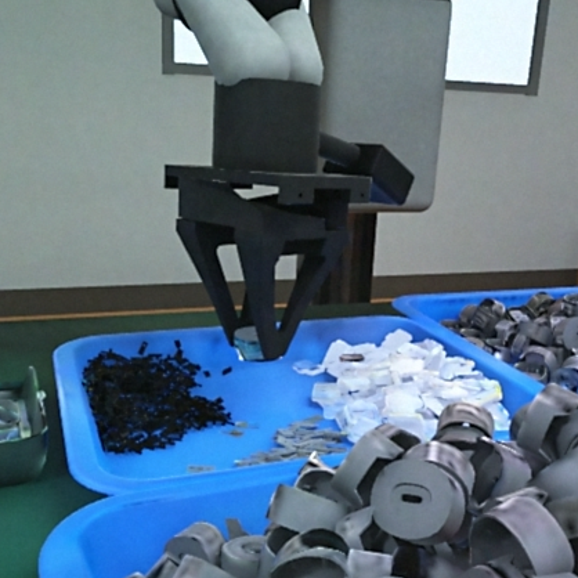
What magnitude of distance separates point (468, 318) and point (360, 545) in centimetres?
43.1

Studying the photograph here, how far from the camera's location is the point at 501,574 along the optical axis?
0.182 m

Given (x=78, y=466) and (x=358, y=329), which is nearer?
(x=78, y=466)

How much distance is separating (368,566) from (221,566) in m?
0.082

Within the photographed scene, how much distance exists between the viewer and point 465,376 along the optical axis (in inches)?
18.79

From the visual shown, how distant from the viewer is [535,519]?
185 millimetres

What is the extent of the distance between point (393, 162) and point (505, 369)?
0.157 meters

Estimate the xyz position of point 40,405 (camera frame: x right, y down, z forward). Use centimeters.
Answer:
(-13.6, 6.4, 39.6)

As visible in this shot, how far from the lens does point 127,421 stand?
42.0cm

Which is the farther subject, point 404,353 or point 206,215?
point 404,353

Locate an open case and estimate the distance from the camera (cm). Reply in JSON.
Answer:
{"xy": [20, 463], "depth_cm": 36.1}

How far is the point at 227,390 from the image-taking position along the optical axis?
19.37 inches

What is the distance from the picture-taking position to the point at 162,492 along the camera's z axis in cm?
30.2

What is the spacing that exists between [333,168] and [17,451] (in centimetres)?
23.9

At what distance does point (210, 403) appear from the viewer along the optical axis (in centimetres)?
45.4

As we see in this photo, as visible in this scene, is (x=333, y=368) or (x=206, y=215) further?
(x=333, y=368)

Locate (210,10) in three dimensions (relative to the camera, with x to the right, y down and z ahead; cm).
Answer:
(-3.8, -13.6, 35.6)

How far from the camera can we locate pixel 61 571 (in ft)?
0.823
